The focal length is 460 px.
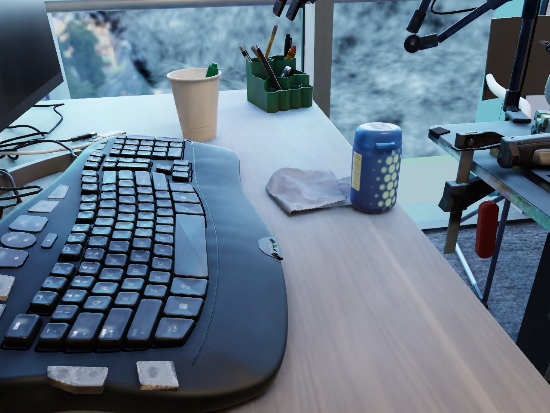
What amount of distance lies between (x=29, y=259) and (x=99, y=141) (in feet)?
1.000

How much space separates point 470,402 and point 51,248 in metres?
0.356

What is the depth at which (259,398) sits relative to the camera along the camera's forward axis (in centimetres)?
32.3

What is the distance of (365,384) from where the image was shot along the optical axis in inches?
13.05

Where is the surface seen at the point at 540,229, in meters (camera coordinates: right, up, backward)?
(1.106, -0.096, -1.921)

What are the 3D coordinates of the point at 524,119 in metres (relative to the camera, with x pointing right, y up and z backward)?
(0.434, 0.151, -0.800)

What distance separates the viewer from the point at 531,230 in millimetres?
1913

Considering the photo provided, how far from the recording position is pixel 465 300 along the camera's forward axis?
0.409 m

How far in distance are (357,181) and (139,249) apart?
26.2 cm

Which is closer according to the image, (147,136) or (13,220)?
(13,220)

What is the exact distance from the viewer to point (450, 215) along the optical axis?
27.94 inches

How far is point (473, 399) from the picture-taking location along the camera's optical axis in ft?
1.045

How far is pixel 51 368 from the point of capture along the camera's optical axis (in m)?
0.291

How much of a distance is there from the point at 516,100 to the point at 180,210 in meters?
0.683

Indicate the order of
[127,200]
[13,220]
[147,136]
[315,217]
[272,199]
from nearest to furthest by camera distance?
[13,220]
[127,200]
[315,217]
[272,199]
[147,136]

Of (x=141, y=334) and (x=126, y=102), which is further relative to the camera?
(x=126, y=102)

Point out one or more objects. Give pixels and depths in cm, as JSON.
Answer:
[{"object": "dark pen", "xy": [264, 60], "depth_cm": 89.3}, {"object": "cloth", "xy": [300, 183], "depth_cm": 60.3}, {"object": "cables", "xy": [33, 134], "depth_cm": 80.4}, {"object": "paper cup", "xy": [194, 108], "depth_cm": 74.8}, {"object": "blue gum bottle", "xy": [368, 180], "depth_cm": 52.9}]

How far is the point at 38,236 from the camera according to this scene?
1.368 ft
